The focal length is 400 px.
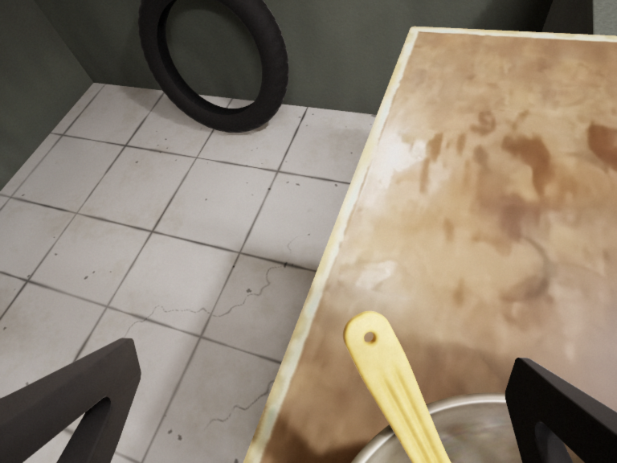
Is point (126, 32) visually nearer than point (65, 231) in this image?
No

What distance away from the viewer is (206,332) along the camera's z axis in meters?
1.039

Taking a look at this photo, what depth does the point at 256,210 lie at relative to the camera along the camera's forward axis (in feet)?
4.012

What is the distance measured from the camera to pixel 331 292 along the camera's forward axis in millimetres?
305

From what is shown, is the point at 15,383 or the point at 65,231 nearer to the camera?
the point at 15,383

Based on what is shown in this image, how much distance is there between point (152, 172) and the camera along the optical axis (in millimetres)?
1380

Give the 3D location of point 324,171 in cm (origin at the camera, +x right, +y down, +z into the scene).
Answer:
(5.0, -19.0, 126.2)

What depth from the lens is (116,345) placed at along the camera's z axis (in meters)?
0.098

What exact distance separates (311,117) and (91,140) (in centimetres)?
85.0

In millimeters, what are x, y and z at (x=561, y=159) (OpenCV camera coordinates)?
(214, -61, 336)

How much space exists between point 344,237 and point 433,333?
102mm

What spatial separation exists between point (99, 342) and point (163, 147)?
27.79 inches

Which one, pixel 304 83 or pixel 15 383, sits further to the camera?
pixel 304 83

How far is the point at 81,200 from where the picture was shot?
1361mm

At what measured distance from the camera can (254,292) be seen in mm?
1077

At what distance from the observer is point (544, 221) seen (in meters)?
0.309

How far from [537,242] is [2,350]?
1.343 meters
